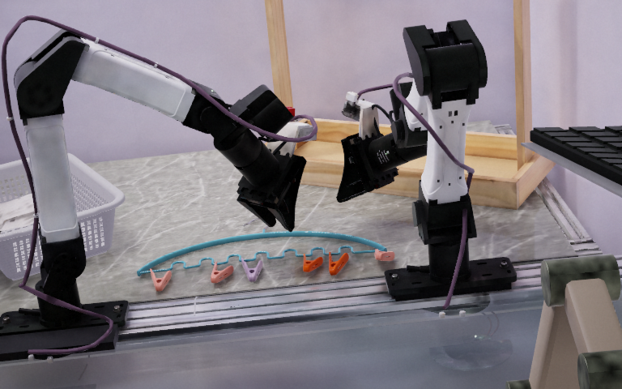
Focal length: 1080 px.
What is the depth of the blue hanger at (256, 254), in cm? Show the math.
Physical size ≈ 40.4 cm
Edges: (144, 265), (378, 243)
Size in pixels = √((378 − 144)² + (265 − 243)²) = 235 px
Depth = focal length × physical size / size in pixels = 1080 × 40.4 / 235 = 185.7 cm
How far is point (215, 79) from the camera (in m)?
2.341
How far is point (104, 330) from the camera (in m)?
1.633
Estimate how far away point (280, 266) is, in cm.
181.3
